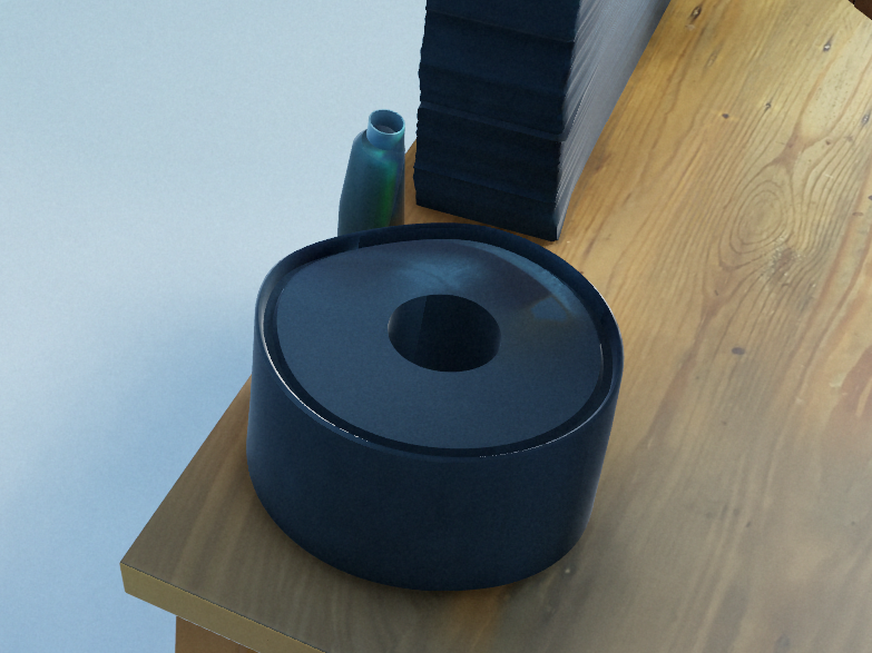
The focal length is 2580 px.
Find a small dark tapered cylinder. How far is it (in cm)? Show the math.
Location: (376, 169)
Opposite edges: (346, 172), (405, 172)
Apparent span = 405 − 346 = 59 px
Real span ≈ 3.5 cm
Distance = focal length × real span / apparent span = 2580 × 3.5 / 59 = 153.1 cm
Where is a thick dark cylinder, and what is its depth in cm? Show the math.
Location: (466, 446)
Opposite edges: (250, 394), (613, 417)
Apparent span = √((613 − 250)² + (417 − 394)²) = 364 px
Real span ≈ 18.8 cm
Distance = focal length × real span / apparent span = 2580 × 18.8 / 364 = 133.3 cm
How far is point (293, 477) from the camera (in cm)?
133.4
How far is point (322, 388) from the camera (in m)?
1.318
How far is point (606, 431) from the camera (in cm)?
133.4
